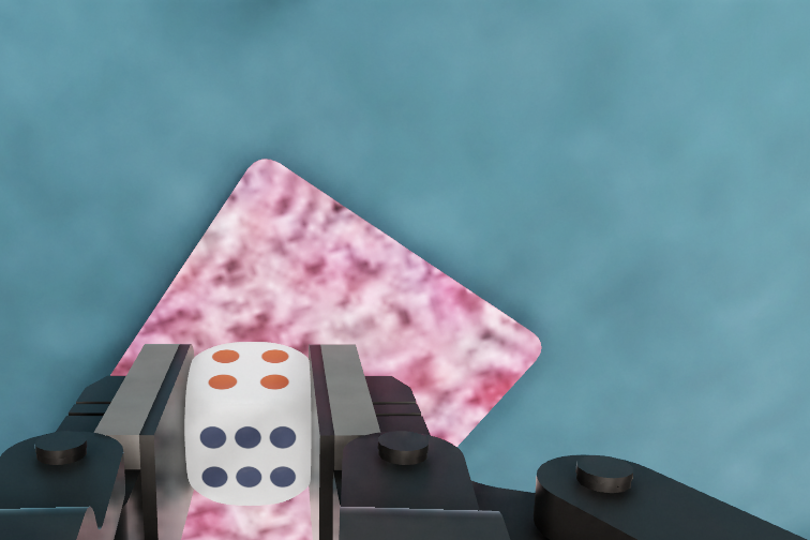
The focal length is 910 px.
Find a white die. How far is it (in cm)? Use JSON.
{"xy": [241, 384], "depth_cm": 12.4}
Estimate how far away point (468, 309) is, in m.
0.14
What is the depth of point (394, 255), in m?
0.14
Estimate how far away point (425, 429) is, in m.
0.11
